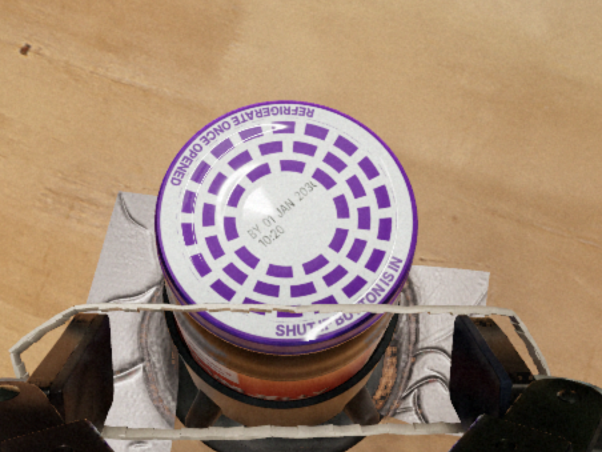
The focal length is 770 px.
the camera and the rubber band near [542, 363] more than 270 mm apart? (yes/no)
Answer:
No
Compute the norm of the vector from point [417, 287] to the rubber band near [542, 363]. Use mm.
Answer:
166 mm
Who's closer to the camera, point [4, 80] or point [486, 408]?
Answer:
Point [486, 408]
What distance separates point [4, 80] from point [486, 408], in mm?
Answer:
294 mm
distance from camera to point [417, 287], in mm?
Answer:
328 mm
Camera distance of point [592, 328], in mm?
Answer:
325 mm
